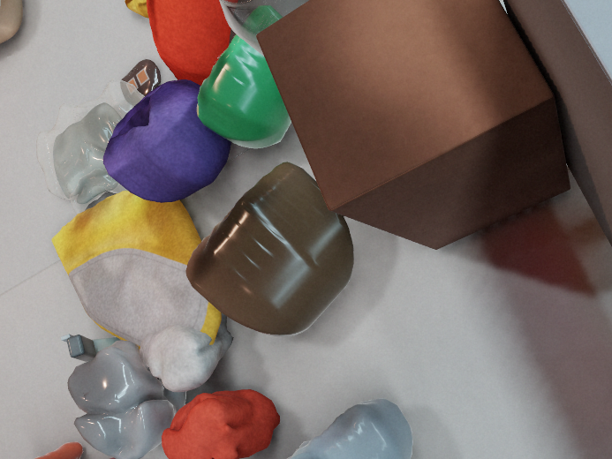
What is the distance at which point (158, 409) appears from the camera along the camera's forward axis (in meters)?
0.534

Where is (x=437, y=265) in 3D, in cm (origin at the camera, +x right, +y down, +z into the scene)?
(11.2, 3.1, 50.6)

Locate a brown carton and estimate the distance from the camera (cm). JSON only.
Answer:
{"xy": [420, 85], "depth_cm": 29.0}

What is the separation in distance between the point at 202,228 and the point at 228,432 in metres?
0.218

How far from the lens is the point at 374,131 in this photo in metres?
0.297

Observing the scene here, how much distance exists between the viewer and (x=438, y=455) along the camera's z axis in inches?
19.11

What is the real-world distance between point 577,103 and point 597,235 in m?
0.261

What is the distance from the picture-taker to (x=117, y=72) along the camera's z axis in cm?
69.6

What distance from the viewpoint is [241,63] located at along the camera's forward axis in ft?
1.601

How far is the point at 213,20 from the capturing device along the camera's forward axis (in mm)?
566

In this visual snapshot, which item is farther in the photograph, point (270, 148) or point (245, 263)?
point (270, 148)

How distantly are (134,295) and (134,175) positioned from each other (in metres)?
0.124

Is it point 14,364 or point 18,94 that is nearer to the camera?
point 14,364

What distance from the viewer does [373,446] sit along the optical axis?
42.5cm

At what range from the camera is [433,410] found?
0.492 metres

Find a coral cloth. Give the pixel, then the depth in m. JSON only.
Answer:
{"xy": [247, 417], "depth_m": 0.511}

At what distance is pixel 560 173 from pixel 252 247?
0.233 metres

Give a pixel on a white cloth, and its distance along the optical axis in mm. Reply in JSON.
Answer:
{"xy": [188, 364], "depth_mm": 510}

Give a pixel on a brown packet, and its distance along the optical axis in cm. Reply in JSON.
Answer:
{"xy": [276, 228], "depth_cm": 46.9}

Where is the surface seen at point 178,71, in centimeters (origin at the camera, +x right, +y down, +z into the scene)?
(-12.8, -15.9, 59.8)

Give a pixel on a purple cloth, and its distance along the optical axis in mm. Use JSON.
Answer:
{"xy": [185, 154], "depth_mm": 516}

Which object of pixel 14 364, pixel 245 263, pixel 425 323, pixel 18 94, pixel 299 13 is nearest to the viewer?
pixel 299 13
